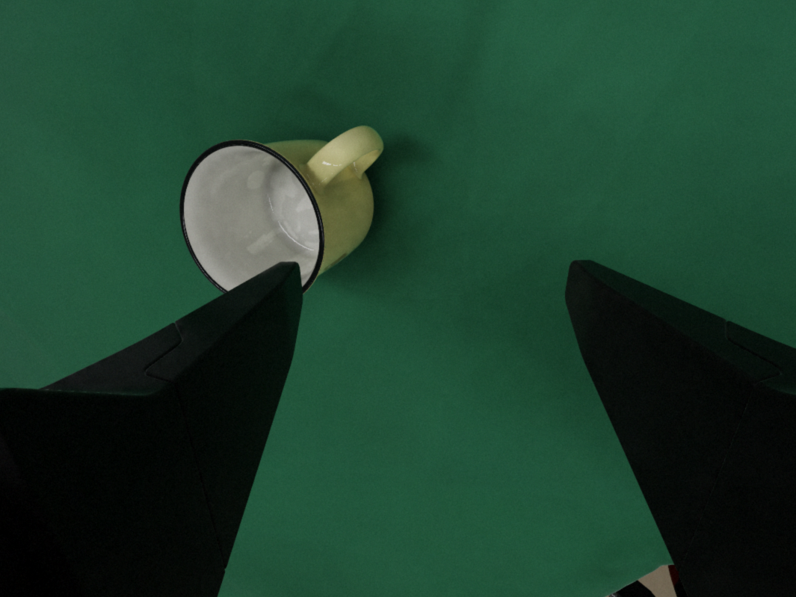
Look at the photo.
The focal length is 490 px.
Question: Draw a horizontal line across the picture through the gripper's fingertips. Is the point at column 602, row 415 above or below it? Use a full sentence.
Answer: In the picture, the point at column 602, row 415 is below the gripper's fingertips.

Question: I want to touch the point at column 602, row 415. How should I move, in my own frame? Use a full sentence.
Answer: The move is 0.125 m to the right, 0.182 m down and 0.142 m forward.

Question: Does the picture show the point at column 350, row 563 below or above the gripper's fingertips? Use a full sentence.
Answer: The point at column 350, row 563 appears below the gripper's fingertips in the picture.

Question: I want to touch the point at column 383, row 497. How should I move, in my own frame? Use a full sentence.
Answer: The move is 0.019 m to the left, 0.310 m down and 0.176 m forward.

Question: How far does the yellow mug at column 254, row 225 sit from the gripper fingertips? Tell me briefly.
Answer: 0.252 m in a straight line.

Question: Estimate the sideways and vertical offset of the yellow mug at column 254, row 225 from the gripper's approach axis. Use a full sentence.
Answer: It's 0.108 m to the left and 0.079 m down in the gripper's frame.

